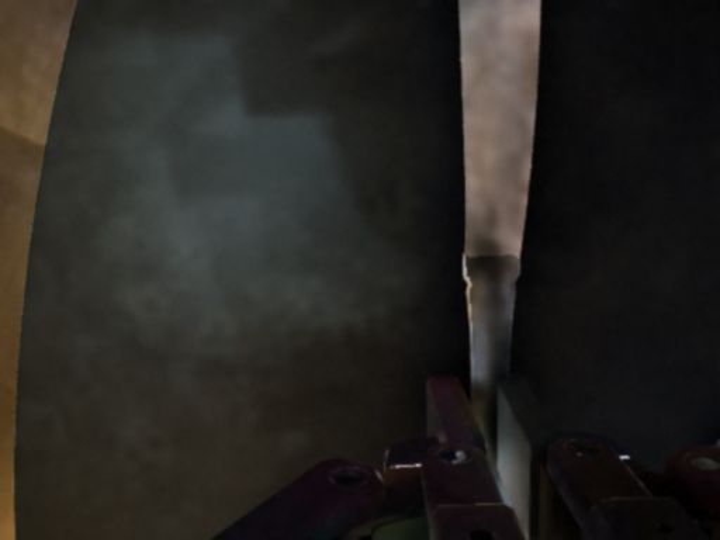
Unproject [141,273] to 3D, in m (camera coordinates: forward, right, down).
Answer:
(0.178, -0.055, 0.001)

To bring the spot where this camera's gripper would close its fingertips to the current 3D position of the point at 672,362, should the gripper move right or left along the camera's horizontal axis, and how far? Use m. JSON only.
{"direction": "right", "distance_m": 0.054}

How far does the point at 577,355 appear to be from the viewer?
0.605 feet

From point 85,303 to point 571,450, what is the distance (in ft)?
0.400

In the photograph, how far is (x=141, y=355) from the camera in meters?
0.183

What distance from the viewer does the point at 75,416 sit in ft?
0.610

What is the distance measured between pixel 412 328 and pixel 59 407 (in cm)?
9.4

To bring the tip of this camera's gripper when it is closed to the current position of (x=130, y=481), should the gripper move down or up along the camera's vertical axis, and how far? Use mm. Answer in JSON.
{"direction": "down", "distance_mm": 22}

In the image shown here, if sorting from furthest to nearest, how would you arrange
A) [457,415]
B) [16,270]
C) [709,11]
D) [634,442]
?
[16,270], [634,442], [709,11], [457,415]

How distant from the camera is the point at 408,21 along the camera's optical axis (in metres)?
0.166

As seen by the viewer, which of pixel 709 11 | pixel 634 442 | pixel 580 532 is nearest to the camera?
pixel 580 532

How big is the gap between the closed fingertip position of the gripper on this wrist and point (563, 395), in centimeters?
3.1

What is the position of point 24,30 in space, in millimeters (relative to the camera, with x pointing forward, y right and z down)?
(856, -403, -288)

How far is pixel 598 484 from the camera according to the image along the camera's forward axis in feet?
0.370

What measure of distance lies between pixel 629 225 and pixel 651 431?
56 mm

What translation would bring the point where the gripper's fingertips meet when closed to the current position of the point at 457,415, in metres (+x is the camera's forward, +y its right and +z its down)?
(-0.025, -0.007, -0.005)

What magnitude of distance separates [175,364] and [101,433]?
0.091 feet

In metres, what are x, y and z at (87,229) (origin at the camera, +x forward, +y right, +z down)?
(0.175, -0.067, -0.010)

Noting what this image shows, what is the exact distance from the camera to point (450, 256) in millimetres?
178

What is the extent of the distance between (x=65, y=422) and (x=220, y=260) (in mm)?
60

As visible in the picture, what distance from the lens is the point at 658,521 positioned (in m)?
0.096

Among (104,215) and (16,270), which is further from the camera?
(16,270)

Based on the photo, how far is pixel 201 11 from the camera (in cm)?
16.4

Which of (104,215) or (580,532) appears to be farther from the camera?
(104,215)

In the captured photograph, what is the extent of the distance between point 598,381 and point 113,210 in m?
0.131

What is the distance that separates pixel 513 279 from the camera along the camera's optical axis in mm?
157

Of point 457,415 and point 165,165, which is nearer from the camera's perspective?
point 457,415
